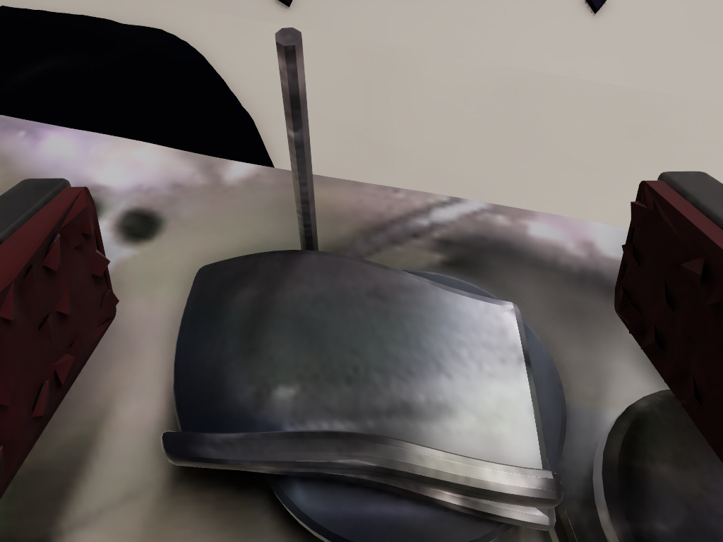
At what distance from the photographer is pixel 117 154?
0.376 feet

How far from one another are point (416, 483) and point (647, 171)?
1.213 feet

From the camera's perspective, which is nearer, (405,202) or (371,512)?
(371,512)

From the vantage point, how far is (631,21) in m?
0.459

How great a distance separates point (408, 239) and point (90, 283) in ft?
0.167

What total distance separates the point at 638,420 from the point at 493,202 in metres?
0.309

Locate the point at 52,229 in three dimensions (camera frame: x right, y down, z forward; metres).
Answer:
(-0.030, -0.004, 0.060)

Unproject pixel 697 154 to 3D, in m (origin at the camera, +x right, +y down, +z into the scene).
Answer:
(0.212, -0.074, 0.397)

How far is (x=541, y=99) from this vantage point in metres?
0.420

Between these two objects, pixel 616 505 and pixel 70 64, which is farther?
pixel 70 64

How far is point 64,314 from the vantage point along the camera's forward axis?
0.206 ft

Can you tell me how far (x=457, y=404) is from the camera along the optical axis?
7.9 centimetres

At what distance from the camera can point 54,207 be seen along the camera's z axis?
0.207 ft

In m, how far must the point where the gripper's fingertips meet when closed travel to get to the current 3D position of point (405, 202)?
0.036

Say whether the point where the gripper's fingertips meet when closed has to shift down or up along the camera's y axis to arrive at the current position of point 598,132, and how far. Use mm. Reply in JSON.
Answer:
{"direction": "up", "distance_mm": 87}

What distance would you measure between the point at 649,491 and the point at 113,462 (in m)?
0.068

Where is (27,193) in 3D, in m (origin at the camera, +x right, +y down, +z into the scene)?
(-0.035, -0.008, 0.065)

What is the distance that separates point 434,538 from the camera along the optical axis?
0.073m

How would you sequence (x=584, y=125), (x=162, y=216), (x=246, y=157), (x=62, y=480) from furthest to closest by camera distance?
(x=584, y=125) > (x=246, y=157) > (x=162, y=216) > (x=62, y=480)

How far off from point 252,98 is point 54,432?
36.3 cm

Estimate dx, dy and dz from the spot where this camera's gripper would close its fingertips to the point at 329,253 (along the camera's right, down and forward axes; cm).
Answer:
(-0.5, 0.0, 1.7)

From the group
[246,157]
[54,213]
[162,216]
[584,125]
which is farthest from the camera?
[584,125]

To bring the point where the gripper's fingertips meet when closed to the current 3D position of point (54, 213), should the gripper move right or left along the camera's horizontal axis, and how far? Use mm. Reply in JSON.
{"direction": "left", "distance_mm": 31}

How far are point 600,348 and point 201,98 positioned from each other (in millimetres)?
365

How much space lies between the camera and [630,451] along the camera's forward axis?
0.252 ft

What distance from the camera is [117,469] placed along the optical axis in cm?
8.4

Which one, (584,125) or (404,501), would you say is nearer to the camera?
(404,501)
